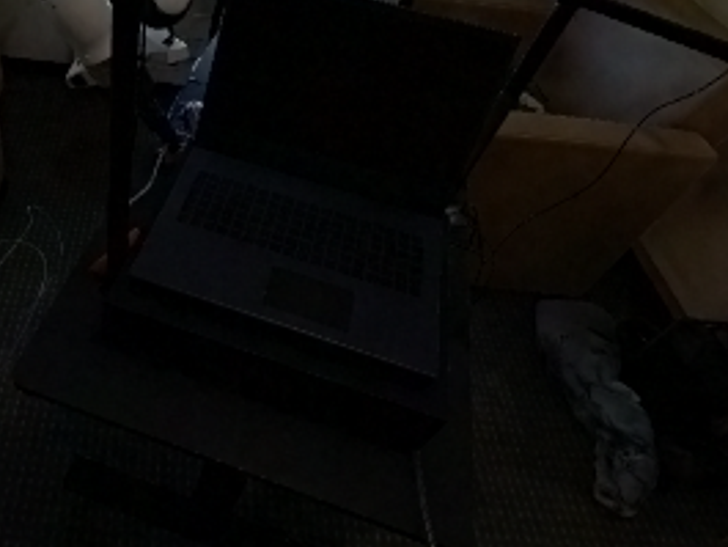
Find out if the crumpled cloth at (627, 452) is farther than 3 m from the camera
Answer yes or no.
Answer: no
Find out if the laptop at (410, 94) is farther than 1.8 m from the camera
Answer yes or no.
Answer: no
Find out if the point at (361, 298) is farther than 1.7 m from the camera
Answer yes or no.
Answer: no
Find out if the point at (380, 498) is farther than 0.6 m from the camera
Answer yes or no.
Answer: yes
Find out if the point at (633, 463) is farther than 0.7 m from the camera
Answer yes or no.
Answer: yes
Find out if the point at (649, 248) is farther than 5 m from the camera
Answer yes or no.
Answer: no
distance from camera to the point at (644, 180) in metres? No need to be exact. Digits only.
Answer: 1.7
